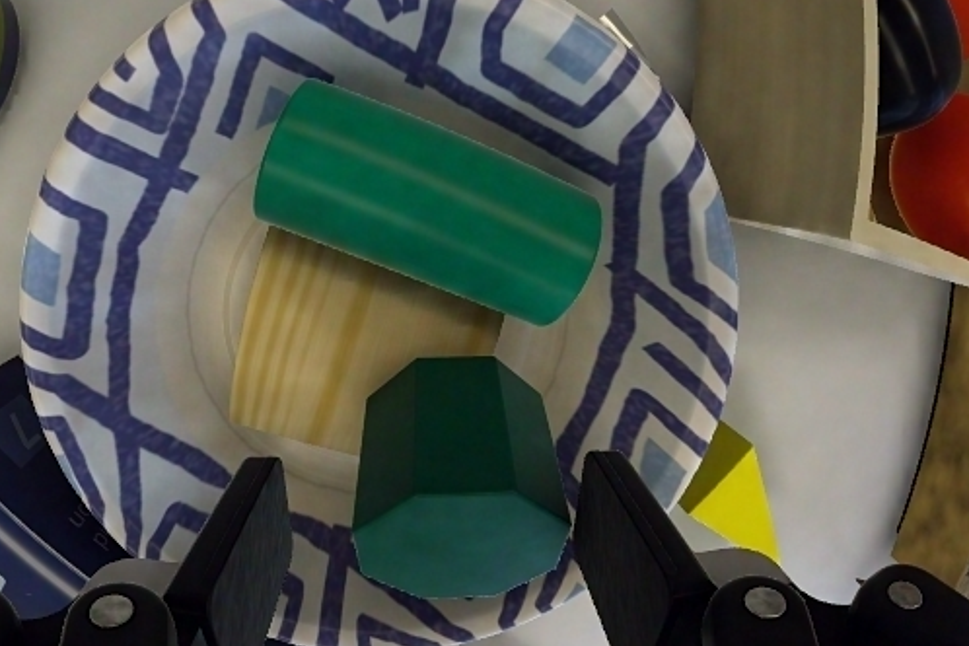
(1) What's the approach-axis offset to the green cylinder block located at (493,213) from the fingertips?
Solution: 7 millimetres
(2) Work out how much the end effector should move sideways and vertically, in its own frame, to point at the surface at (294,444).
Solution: Left 35 millimetres, down 12 millimetres
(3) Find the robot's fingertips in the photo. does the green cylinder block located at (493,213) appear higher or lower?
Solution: Higher
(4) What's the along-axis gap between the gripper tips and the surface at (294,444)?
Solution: 40 millimetres
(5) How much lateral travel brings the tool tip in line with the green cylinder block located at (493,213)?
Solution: Right 10 millimetres
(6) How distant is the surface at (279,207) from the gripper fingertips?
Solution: 57 millimetres
